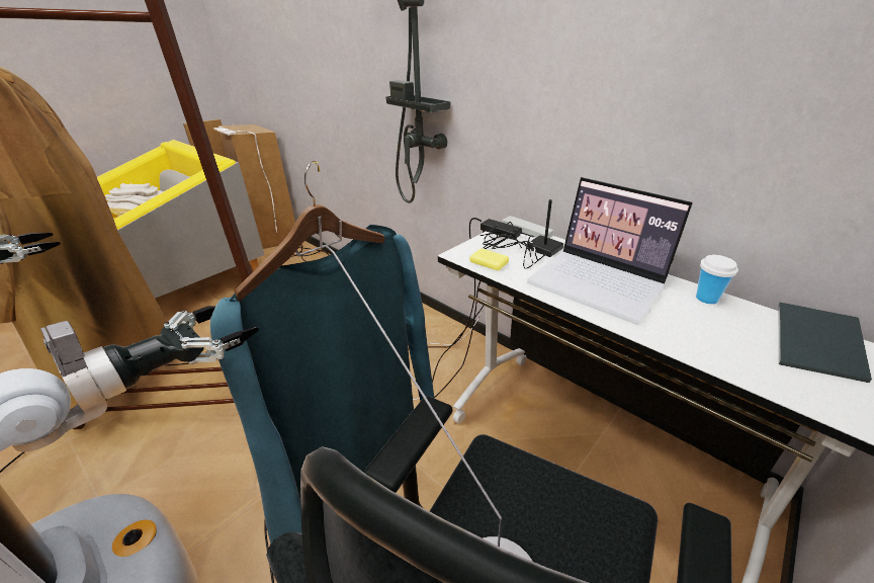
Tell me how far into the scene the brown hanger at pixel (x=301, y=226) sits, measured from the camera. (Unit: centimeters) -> 75.4
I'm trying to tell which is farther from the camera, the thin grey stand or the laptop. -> laptop
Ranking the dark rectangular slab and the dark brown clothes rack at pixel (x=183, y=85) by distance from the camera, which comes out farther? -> dark brown clothes rack
